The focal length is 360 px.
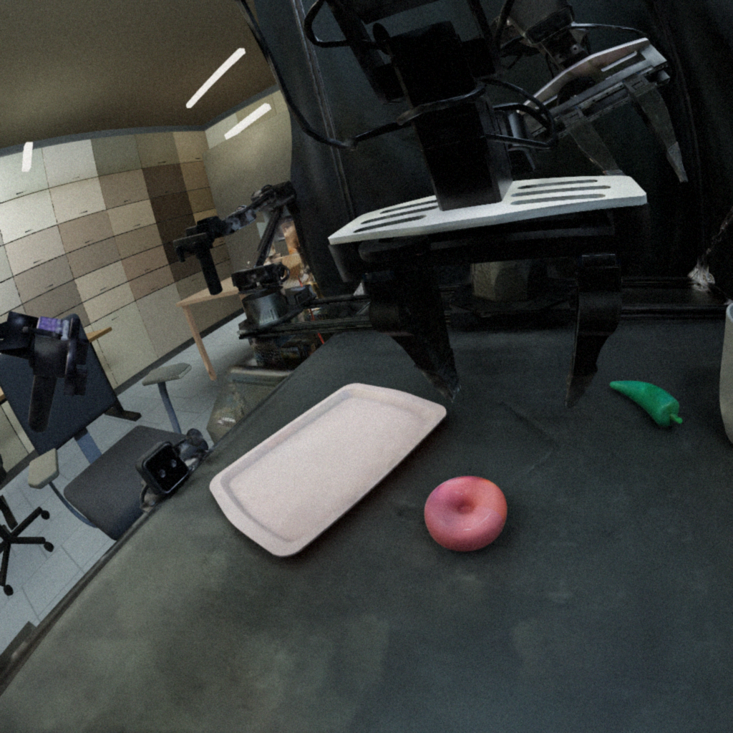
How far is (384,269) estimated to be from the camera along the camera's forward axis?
0.173 m

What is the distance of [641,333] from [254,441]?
21.01 inches

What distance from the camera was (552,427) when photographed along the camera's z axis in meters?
0.305

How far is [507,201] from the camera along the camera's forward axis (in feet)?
0.423

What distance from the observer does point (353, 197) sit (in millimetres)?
760

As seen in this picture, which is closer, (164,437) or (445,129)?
(445,129)

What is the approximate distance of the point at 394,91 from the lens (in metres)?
0.124

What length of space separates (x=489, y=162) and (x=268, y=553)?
29.0cm

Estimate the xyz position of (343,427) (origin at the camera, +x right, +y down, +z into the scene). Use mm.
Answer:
(-25, 66, 385)

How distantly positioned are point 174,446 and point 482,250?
354 millimetres

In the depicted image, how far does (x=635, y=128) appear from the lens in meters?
0.435

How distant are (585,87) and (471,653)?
1.372ft

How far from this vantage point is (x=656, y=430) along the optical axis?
254 mm

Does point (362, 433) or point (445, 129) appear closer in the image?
point (445, 129)

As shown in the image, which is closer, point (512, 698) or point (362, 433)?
point (512, 698)

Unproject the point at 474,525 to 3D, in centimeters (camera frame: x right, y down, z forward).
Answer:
(6.8, 10.1, 20.7)

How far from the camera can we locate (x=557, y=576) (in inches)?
7.02
